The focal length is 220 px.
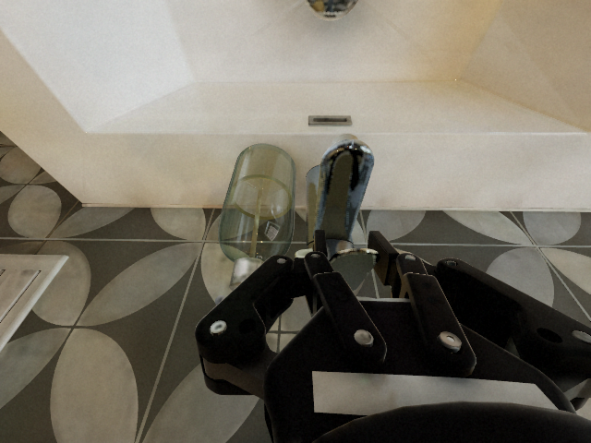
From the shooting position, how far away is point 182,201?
340 millimetres

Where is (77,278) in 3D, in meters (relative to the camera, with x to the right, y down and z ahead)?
(-0.271, 0.070, 0.276)

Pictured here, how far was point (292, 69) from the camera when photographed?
0.308m

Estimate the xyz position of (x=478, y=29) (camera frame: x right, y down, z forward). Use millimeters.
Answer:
(220, -231, 268)

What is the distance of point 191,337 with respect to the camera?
9.22 inches

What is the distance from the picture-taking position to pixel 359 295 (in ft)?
0.849

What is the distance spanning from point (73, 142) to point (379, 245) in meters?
0.355

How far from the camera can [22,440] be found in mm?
188

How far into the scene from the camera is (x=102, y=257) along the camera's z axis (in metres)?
0.294

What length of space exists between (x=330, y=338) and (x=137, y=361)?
0.246m

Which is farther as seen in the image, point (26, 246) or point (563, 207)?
point (563, 207)

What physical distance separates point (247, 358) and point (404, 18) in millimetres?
373

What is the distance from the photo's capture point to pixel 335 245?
0.673ft

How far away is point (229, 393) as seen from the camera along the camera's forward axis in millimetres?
79

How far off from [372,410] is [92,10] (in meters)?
0.365

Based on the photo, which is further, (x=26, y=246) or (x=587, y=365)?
(x=26, y=246)

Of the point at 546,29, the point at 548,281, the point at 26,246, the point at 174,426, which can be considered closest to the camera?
the point at 174,426
